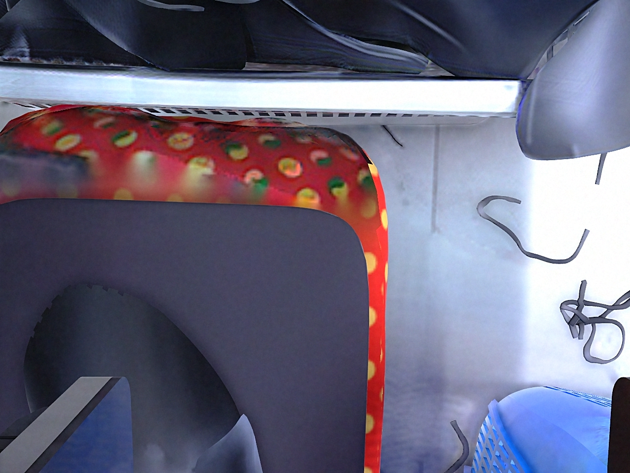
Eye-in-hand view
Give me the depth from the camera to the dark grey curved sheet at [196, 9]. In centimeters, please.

31.3 centimeters

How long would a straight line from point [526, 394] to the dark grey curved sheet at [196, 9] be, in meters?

0.420 meters

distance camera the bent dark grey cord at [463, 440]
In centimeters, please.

60.0 centimeters

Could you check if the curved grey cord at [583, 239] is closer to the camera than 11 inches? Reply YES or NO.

NO

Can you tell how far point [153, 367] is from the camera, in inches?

14.1 inches

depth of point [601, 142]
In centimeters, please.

33.7 centimeters

